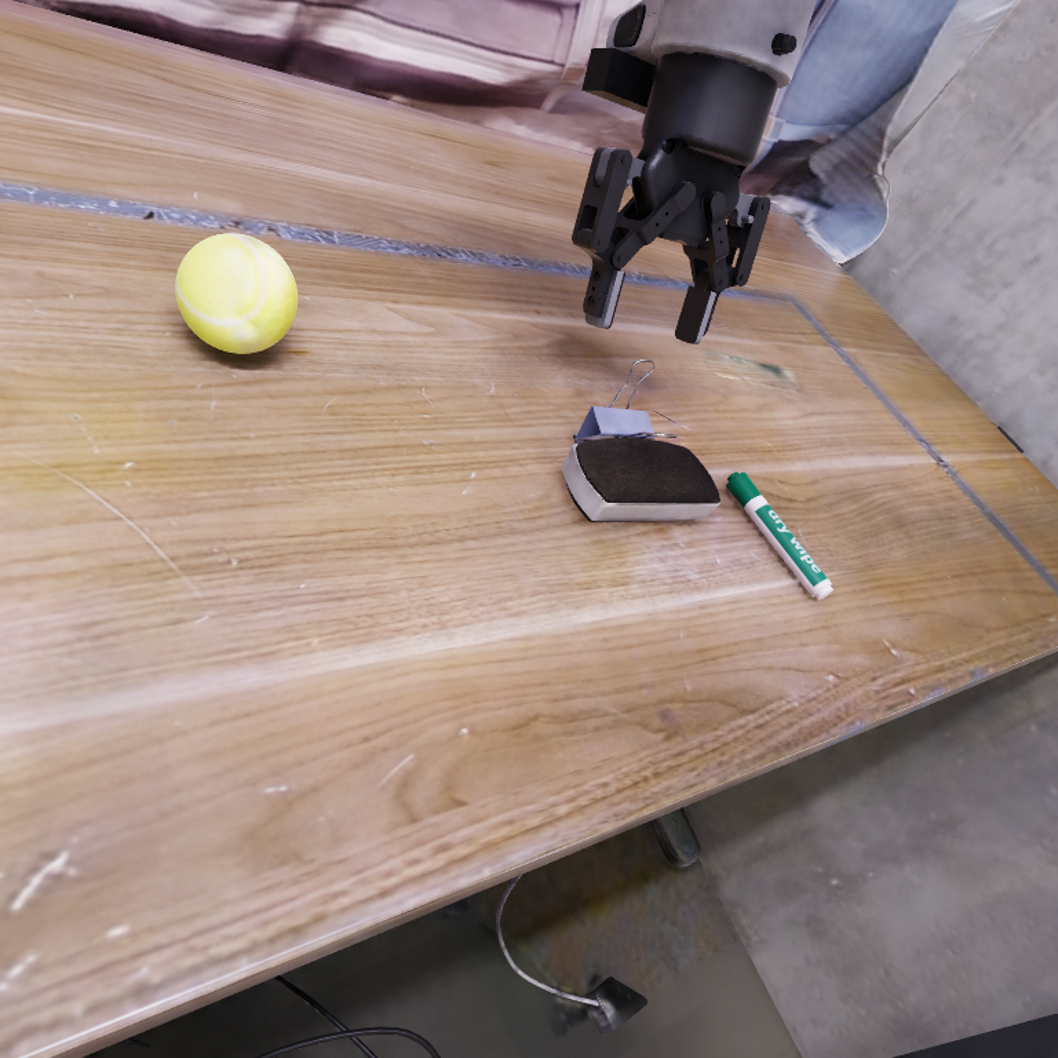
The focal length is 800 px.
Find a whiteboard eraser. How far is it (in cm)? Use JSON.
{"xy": [667, 471], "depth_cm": 55.1}
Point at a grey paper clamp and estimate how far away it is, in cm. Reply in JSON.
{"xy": [635, 420], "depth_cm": 57.2}
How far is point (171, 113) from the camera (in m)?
0.620
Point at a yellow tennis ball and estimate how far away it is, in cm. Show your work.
Pixel: (229, 296)
Edge pixels: (176, 294), (297, 294)
Size in pixels = 297 − 176 = 121 px
Real size ≈ 6.4 cm
Depth = focal length × real size ÷ size in pixels = 800 × 6.4 ÷ 121 = 42.3 cm
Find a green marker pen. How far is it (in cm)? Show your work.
Pixel: (762, 513)
Edge pixels: (731, 473), (826, 596)
Size in pixels = √((826 − 731)² + (596 − 473)²) = 155 px
Real size ≈ 11.5 cm
Depth = focal length × real size ÷ size in pixels = 800 × 11.5 ÷ 155 = 59.4 cm
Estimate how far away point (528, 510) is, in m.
0.503
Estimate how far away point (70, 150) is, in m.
0.533
